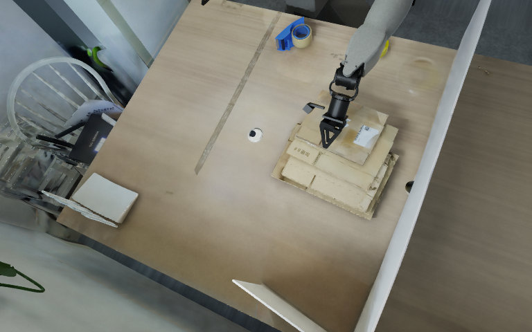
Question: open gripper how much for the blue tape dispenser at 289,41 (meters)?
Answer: 0.10 m

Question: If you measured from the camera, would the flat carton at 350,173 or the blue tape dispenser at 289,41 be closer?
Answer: the flat carton

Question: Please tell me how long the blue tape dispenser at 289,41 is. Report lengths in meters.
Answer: 0.16 m

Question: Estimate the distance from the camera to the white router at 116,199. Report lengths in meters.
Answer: 1.33 m

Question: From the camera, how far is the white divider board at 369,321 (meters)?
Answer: 0.81 m

